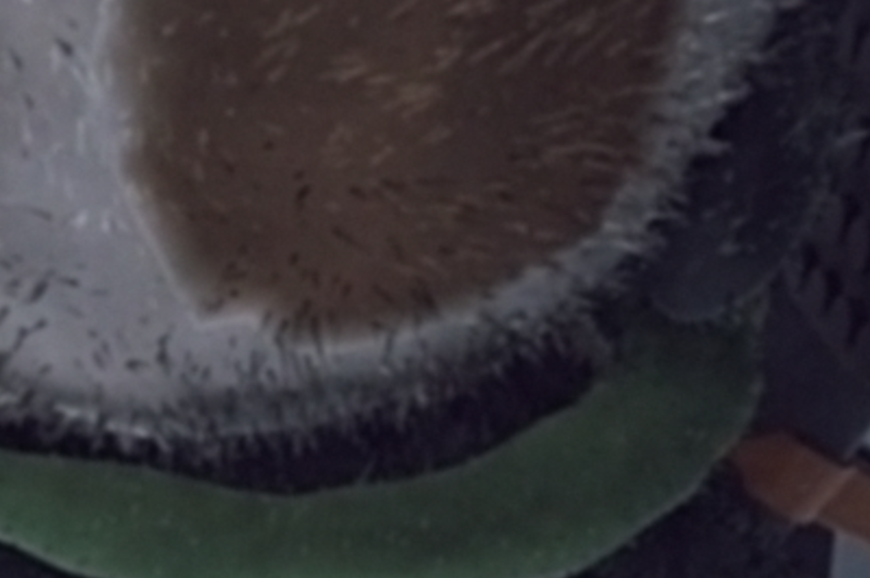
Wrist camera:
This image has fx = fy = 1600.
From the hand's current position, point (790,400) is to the right.
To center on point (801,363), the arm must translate right.
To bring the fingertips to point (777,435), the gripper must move 13.2 centimeters to the right, 16.0 centimeters down and 23.3 centimeters forward.
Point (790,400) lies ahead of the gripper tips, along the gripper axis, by 23.5 centimeters.
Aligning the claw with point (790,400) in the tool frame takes 13.5 centimeters to the right and 15.1 centimeters down.
